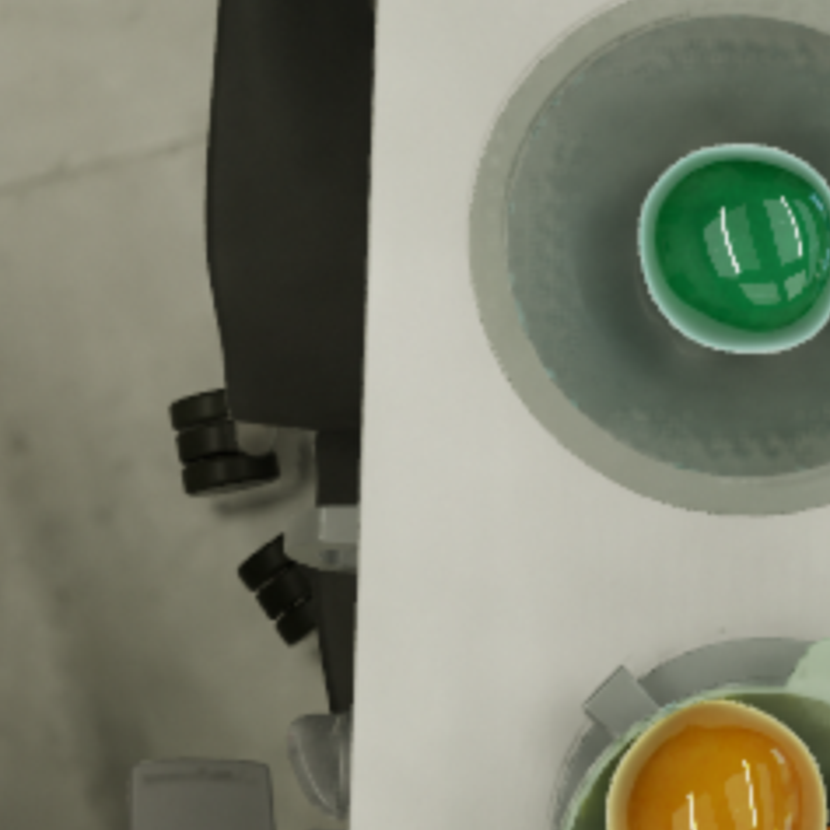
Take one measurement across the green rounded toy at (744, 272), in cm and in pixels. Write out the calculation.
Physical size ≈ 6.5 cm
Endpoints: (744, 143), (744, 352)
Size in the image = 352 − 143 = 209 px
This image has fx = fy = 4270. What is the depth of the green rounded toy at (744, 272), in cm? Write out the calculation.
Depth = focal length × physical size / size in the image = 4270 × 6.5 / 209 = 132.8 cm
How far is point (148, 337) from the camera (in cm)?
219.8
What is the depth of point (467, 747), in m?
1.277
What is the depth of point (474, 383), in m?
1.300
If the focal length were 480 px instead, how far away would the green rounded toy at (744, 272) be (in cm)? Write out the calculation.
Depth = focal length × physical size / size in the image = 480 × 6.5 / 209 = 14.9 cm
